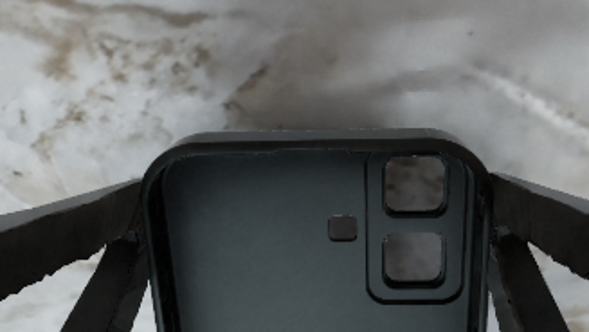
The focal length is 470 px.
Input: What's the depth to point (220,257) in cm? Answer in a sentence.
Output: The distance from the camera to point (220,257) comes out to 11.5 cm.
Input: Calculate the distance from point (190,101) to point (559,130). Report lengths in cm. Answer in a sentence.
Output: The vector from point (190,101) to point (559,130) has a length of 11.0 cm.
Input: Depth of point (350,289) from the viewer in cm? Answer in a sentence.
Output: Along the camera's viewing axis, point (350,289) is 11.5 cm out.
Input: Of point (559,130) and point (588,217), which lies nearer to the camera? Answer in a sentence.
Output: Out of point (559,130) and point (588,217), closest to the camera is point (588,217).
